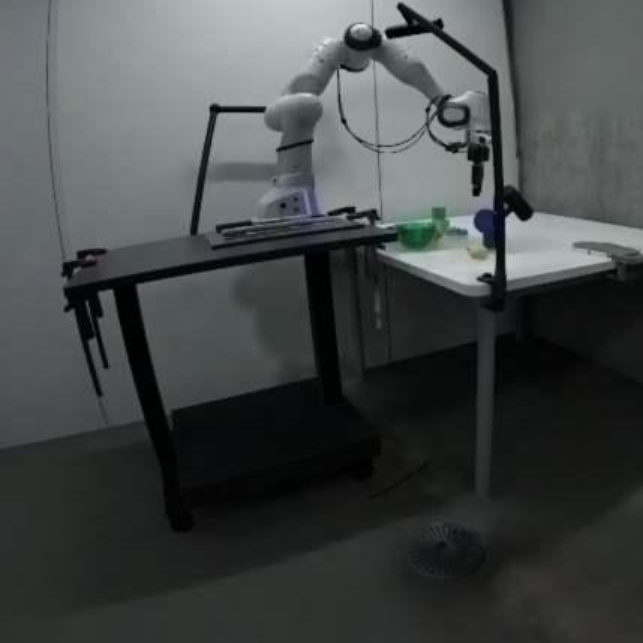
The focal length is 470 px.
The spot at pixel (144, 537) — depth in meters? Digits only.
1.40
What's the range from the camera to the grey plate at (627, 269) in meters? Digits only.
1.18
How much distance separates the camera from the spot at pixel (189, 258) in meters? Digits only.
1.19
Using depth, how far is the grey plate at (627, 269) from the spot at pixel (72, 219) in meters? Digits only.
2.11
Check if the spot at pixel (84, 98) is closer to camera than the spot at pixel (290, 517). Reply YES or NO.
NO.
